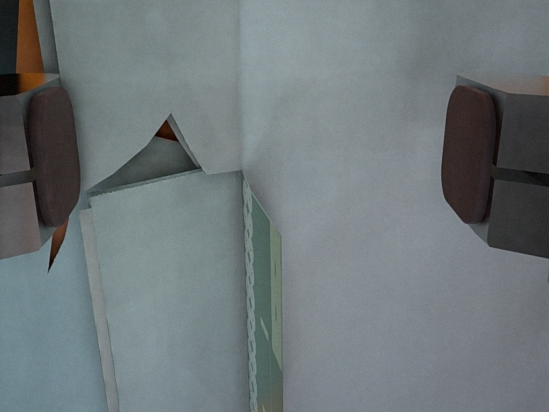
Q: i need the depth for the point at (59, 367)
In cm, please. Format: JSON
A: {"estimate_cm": 20.2}
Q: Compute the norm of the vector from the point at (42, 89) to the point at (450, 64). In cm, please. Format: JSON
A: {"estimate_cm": 13.4}
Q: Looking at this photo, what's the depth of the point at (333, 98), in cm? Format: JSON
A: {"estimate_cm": 18.6}
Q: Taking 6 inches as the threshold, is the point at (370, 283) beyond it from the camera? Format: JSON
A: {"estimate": true}
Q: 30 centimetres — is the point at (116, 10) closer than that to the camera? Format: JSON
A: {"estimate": true}
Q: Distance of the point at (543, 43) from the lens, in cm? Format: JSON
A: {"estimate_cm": 20.0}
